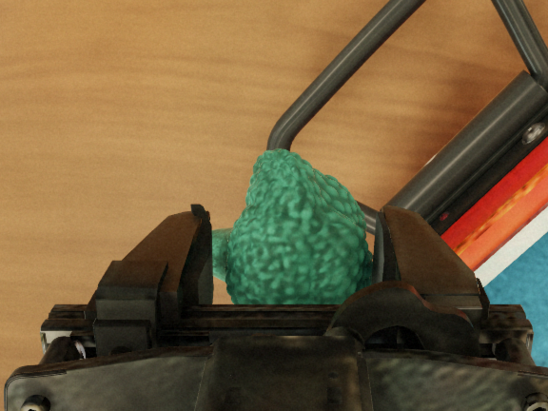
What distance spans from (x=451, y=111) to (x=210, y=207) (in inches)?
4.32

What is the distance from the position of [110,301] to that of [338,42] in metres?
0.174

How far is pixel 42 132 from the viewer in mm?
320

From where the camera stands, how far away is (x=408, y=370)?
127 millimetres

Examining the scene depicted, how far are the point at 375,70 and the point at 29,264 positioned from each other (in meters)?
0.182

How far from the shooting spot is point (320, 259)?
17.2 centimetres

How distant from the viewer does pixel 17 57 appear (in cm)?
31.1

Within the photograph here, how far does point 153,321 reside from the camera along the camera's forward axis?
0.468ft

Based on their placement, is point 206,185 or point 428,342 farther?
point 206,185

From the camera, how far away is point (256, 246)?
16.6cm

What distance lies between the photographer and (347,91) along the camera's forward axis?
290mm

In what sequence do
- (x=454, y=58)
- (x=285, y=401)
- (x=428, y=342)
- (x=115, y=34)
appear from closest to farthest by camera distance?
(x=285, y=401), (x=428, y=342), (x=454, y=58), (x=115, y=34)

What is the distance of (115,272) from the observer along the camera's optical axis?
0.487 ft

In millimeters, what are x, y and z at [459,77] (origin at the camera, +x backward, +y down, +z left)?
(-280, -50, -72)

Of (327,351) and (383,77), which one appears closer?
(327,351)

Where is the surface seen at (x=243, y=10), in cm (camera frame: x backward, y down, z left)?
(-28.8, -7.7, 1.2)

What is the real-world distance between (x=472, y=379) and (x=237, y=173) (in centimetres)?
19.4
